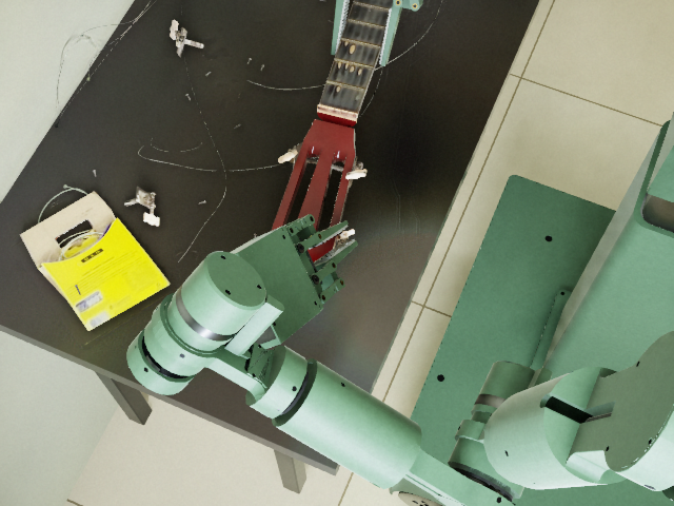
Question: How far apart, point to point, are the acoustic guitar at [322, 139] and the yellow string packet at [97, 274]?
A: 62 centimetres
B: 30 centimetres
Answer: B

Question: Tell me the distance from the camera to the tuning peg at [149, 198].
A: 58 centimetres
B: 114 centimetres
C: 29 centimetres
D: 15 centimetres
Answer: B

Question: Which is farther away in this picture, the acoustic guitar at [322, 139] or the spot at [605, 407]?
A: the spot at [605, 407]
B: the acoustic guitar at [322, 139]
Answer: B

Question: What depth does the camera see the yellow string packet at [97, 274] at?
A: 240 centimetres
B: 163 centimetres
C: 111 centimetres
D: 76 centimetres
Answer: C

